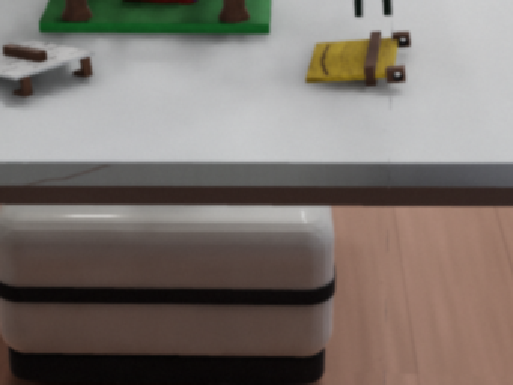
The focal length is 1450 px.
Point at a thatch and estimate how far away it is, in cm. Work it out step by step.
Position in the image: (339, 66)
Opposite edges: (311, 59), (395, 59)
Apparent size = 395 - 311 = 84 px
Real size ≈ 8.6 cm
Depth = focal length · real size / apparent size = 1450 · 8.6 / 84 = 148.5 cm
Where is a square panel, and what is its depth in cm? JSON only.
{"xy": [12, 68], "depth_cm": 143.7}
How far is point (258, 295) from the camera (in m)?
2.078
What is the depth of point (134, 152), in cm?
130.3
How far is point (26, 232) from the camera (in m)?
2.078
